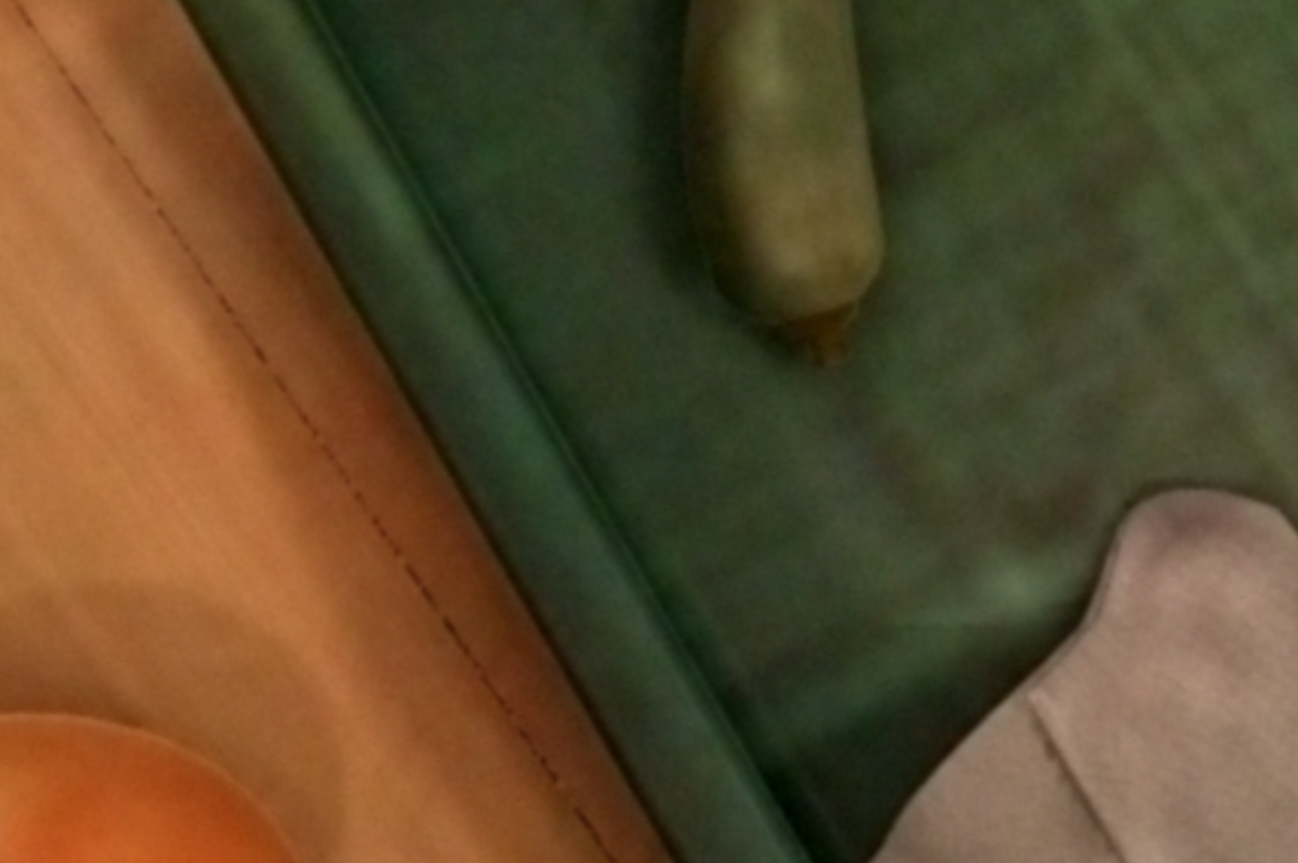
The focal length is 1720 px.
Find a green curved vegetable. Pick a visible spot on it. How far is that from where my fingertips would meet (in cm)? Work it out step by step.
Where the fingertips would meet: at (1023, 766), depth ≈ 9.1 cm
Green curved vegetable: at (779, 113), depth ≈ 28.7 cm
Ahead = object depth - fingertip depth = 28.7 - 9.1 = 19.6 cm
Right of the fingertips ≈ -2.5 cm
Down from the fingertips ≈ -6.3 cm
Distance = sqrt(ahead^2 + right^2 + down^2) = sqrt(19.6^2 + (-2.5)^2 + (-6.3)^2) = 20.7 cm
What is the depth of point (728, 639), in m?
0.304
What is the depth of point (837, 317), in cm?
29.7
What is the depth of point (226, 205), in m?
0.307
